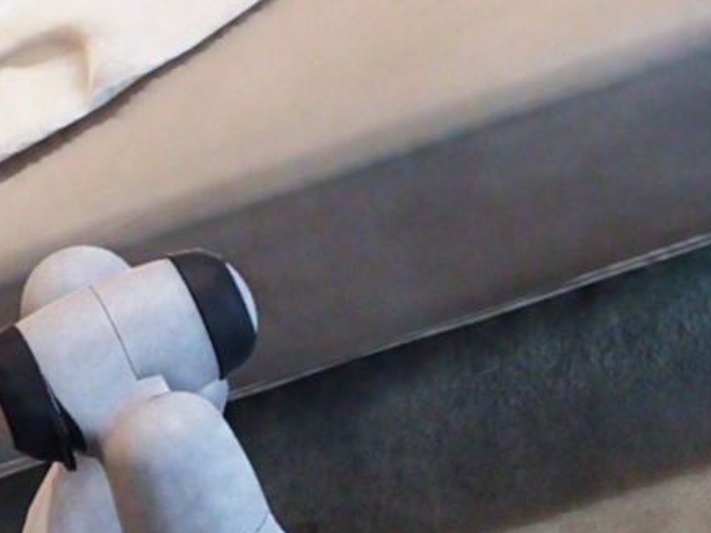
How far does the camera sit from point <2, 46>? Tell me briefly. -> 14.7 feet from the camera.
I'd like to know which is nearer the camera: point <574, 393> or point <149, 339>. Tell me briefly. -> Looks like point <149, 339>.
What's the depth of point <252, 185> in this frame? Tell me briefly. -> Its depth is about 14.2 feet.
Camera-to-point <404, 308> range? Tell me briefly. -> It's roughly 14.7 feet from the lens.
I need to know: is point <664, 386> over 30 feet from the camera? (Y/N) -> N.
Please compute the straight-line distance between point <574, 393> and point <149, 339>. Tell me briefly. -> It comes to 2.6 feet.
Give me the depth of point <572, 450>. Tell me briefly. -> Somewhere near 15.0 feet.
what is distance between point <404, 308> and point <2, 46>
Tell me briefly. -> It comes to 1.4 feet.
